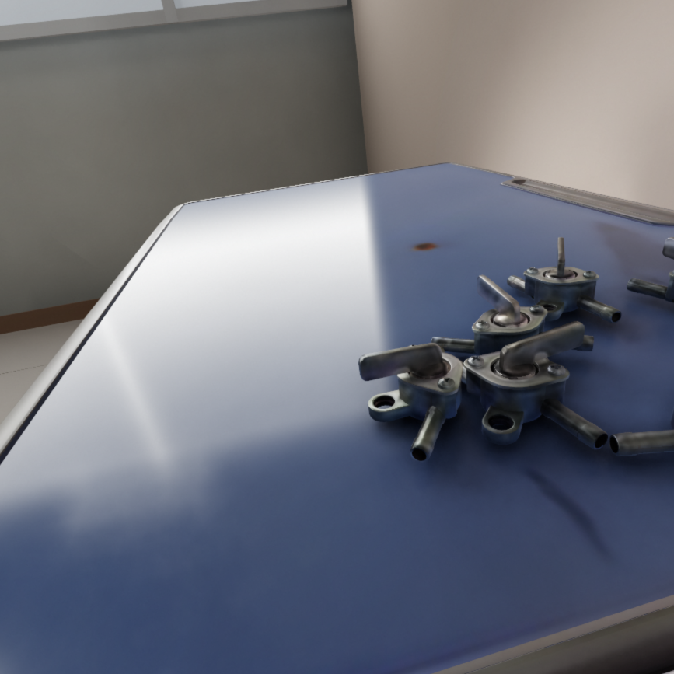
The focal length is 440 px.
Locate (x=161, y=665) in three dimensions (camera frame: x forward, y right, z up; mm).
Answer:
(86, -34, -64)

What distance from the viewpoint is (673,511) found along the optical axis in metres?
0.098

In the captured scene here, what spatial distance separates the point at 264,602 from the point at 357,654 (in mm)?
23

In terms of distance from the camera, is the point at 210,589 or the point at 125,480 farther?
the point at 125,480

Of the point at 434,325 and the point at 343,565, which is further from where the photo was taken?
the point at 434,325

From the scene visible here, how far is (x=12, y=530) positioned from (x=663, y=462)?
17.5cm

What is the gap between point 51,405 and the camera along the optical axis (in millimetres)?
178

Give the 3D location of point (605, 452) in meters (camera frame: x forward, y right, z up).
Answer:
(0.116, 0.073, -0.031)

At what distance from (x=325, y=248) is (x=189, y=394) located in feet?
0.594

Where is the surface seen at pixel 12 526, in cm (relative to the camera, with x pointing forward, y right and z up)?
(12.4, -8.9, -5.2)

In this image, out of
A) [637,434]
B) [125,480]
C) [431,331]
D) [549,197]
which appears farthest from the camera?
[549,197]

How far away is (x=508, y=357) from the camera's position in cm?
12.6

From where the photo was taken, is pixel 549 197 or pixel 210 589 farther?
pixel 549 197

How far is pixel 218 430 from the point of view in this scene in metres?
0.149

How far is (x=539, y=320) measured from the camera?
0.152m

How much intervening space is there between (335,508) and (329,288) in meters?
0.156

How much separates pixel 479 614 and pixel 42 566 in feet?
0.341

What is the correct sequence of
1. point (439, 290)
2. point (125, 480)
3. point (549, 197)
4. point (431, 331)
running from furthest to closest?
1. point (549, 197)
2. point (439, 290)
3. point (431, 331)
4. point (125, 480)

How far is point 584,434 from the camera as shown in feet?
0.372

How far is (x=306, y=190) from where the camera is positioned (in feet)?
1.848

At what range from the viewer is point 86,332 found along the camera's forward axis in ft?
0.779

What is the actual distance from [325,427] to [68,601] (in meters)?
0.077

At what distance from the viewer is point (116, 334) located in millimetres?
232
